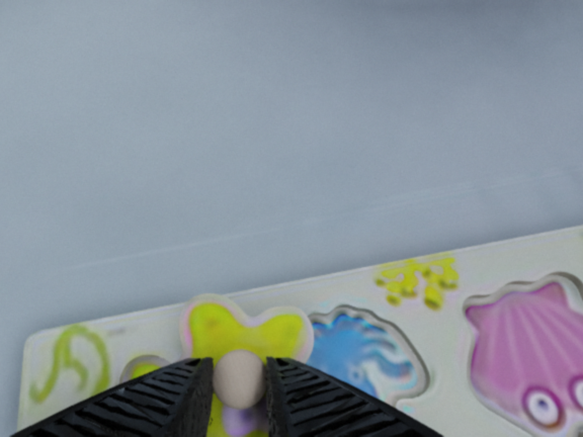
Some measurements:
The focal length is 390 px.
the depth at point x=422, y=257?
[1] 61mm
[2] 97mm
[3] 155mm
3
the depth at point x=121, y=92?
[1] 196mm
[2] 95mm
1
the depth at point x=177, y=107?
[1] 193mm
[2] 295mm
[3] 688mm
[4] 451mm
1
